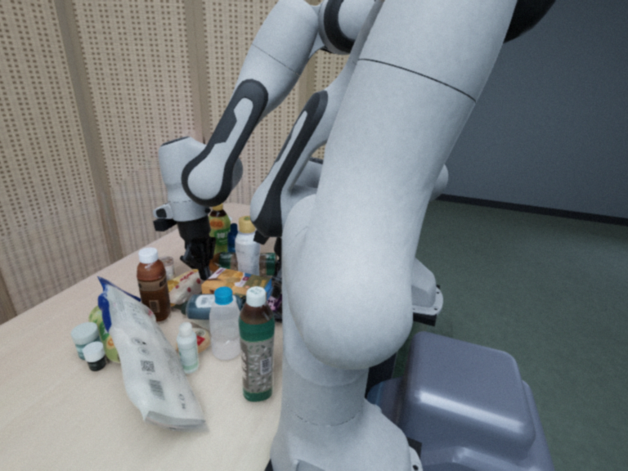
What's the range from the camera to the tea bottle at pixel [252, 343] in cm?

54.2

Which is closest to the camera between the small white capped bottle at pixel [190, 359] and the white plastic bag at pixel [143, 370]?

white plastic bag

Calculate the distance from point [280, 162] to the small white capped bottle at pixel [190, 359]. (Unit: cm)

40.6

camera-to-point [185, 267] minus camera-to-brown bottle at pixel [159, 299] in cm?

25.5

